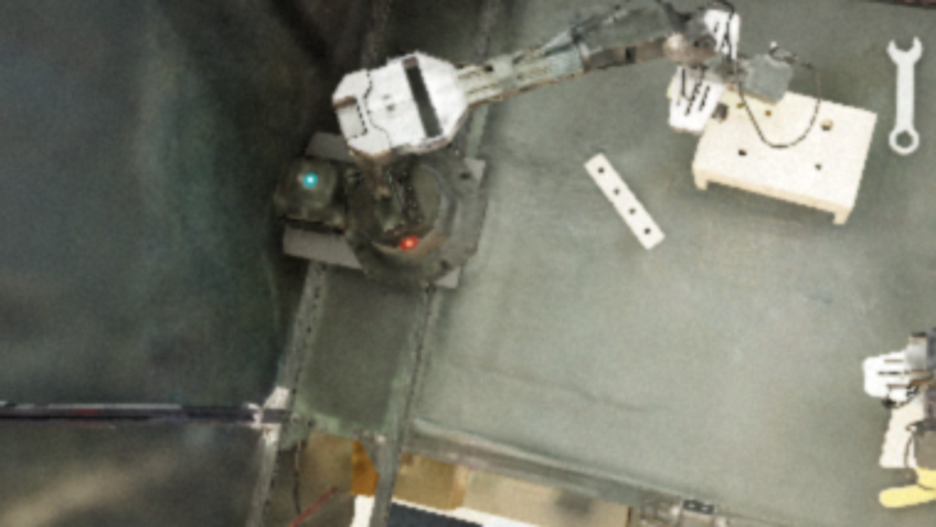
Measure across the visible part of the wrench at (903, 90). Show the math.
Real span ~ 14.4 cm
Opposite edges: (903, 51), (903, 154)
Apparent span = 154 - 51 = 103 px
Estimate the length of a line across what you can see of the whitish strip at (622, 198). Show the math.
Real span ~ 14.8 cm
Opposite edges: (593, 160), (656, 243)
Apparent span = sqrt((656 - 593)**2 + (243 - 160)**2) = 104 px
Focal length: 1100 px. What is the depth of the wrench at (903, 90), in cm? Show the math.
Distance = focal length * real span / apparent span = 1100 * 14.4 / 103 = 153.8 cm
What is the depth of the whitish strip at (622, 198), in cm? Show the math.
Distance = focal length * real span / apparent span = 1100 * 14.8 / 104 = 156.5 cm
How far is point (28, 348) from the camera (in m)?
1.024
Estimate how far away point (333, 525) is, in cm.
192.2
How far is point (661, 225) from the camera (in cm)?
153.0
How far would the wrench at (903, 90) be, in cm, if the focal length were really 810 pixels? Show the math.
Distance = focal length * real span / apparent span = 810 * 14.4 / 103 = 113.2 cm
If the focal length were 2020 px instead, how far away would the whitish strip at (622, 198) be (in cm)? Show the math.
Distance = focal length * real span / apparent span = 2020 * 14.8 / 104 = 287.5 cm
